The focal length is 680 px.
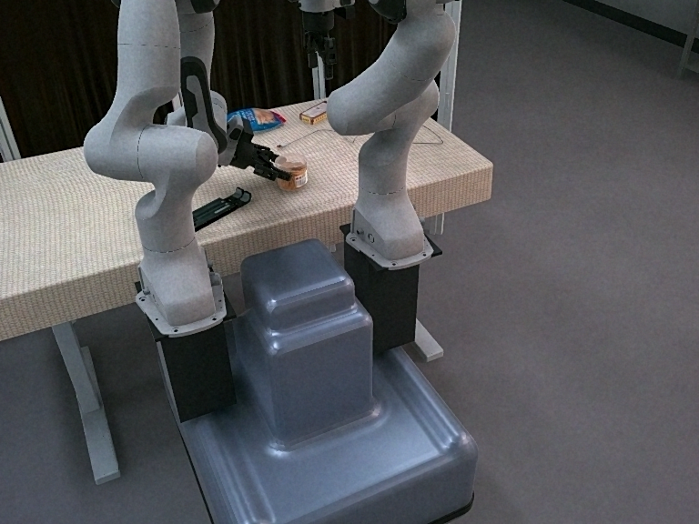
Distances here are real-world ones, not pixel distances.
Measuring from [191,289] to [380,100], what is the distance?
0.54 meters

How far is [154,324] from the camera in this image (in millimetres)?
1395

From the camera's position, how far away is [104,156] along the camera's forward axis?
1.25 metres

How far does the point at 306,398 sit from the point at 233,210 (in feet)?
1.73

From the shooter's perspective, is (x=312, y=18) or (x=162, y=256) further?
(x=312, y=18)

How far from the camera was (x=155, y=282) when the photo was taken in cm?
138.1

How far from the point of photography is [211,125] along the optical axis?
1.54 m

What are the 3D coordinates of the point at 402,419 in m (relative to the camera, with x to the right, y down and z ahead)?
(0.129, 0.382, 1.648)

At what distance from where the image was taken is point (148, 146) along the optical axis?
1238 millimetres

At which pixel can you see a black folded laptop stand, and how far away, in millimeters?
(203,219), 1692 millimeters

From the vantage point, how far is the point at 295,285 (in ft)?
4.77

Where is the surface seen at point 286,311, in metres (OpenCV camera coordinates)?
(-0.132, 0.104, 1.423)

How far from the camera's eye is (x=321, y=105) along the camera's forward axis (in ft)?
7.25

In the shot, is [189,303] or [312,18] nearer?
[189,303]

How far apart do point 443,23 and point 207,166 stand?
49.4 cm

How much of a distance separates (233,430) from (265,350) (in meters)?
0.30

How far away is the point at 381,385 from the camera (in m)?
1.74

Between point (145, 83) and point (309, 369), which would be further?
point (309, 369)
